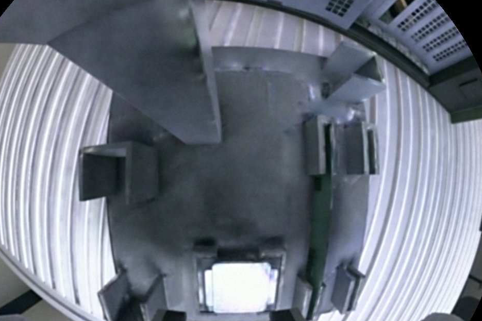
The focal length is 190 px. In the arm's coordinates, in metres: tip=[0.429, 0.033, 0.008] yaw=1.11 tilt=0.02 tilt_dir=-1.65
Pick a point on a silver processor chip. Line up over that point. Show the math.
Silver processor chip: pixel (231, 284)
Going straight down, the gripper lands at: (228, 288)
Offset right in the image ≈ 0.002 m
Offset up in the image ≈ 0.003 m
Image right, in the arm's axes = (cos(yaw), sin(yaw)) = (cos(1.11), sin(1.11)) = (0.445, 0.896)
Image up, in the arm's axes = (-sin(yaw), cos(yaw)) = (-0.896, 0.445)
Move = offset right × image right + offset up × image up = 0.002 × (0.445, 0.896) + 0.003 × (-0.896, 0.445) = (-0.002, 0.003) m
New position = tip + move = (0.429, 0.033) + (-0.002, 0.003) = (0.427, 0.036) m
Length of the move = √((-0.002)² + 0.003²) = 0.004 m
Lined up before moving (within 0.02 m)? 0.004 < 0.02, so yes
